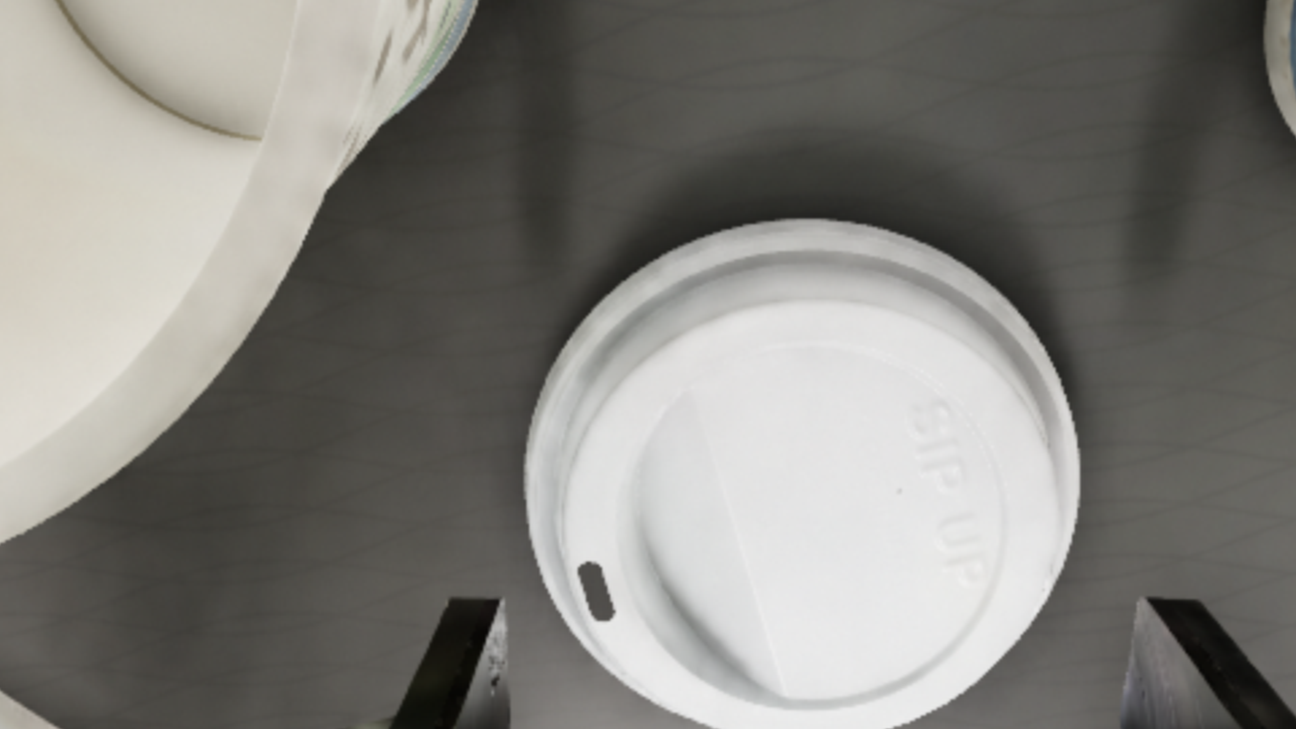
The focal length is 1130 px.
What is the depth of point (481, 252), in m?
0.176
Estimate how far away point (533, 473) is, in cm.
18.0
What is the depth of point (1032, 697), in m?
0.202
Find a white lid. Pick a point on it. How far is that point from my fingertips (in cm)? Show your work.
Where the fingertips would meet: pixel (811, 606), depth ≈ 16.7 cm
White lid: pixel (830, 573), depth ≈ 17.6 cm
Forward = object depth - fingertip depth = 17.6 - 16.7 = 0.9 cm
Right of the fingertips ≈ 0.4 cm
Down from the fingertips ≈ -0.3 cm
Straight-line distance = sqrt(forward^2 + right^2 + down^2) = sqrt(0.9^2 + 0.4^2 + (-0.3)^2) = 1.0 cm
